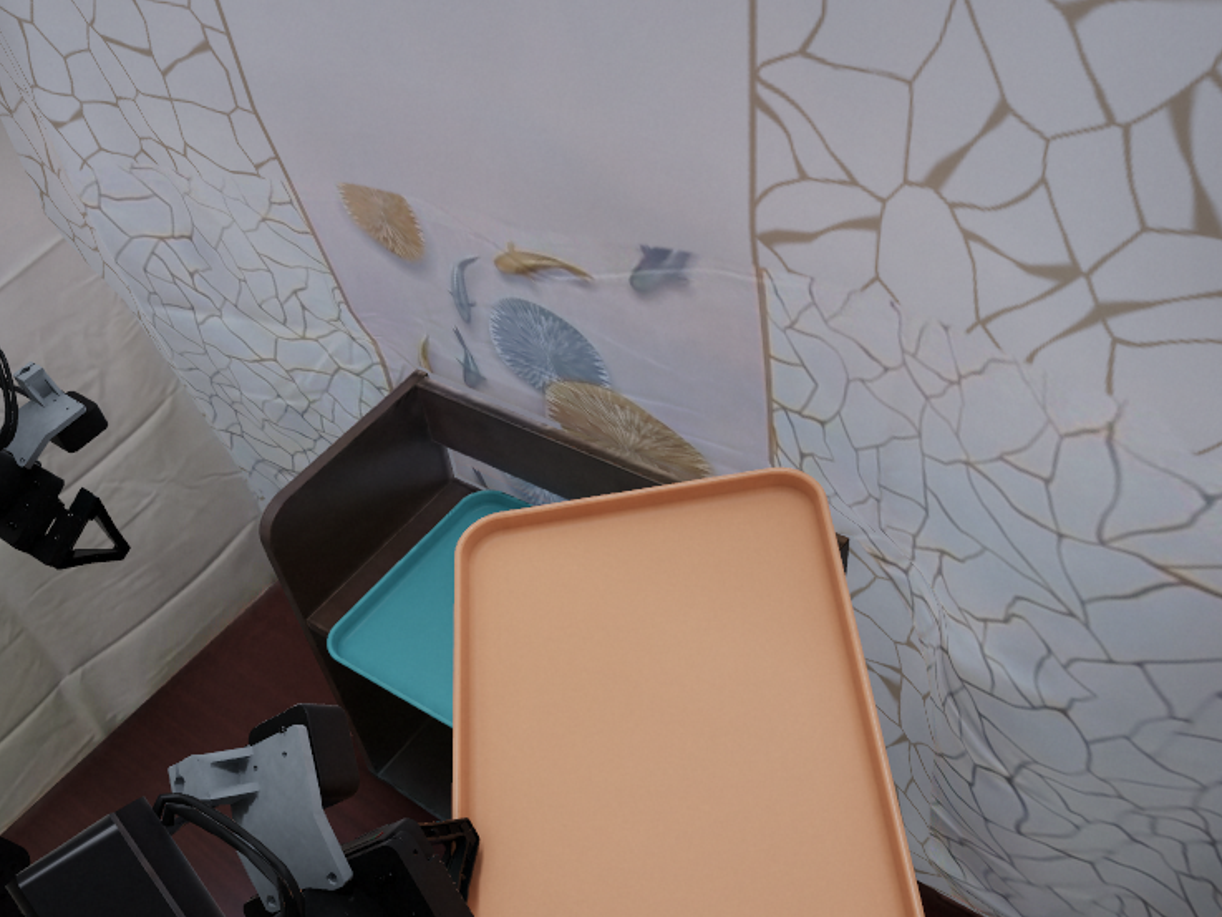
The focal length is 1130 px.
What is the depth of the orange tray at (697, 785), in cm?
57.2
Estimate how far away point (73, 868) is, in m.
0.377
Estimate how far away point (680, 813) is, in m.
0.556
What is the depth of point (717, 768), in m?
0.564
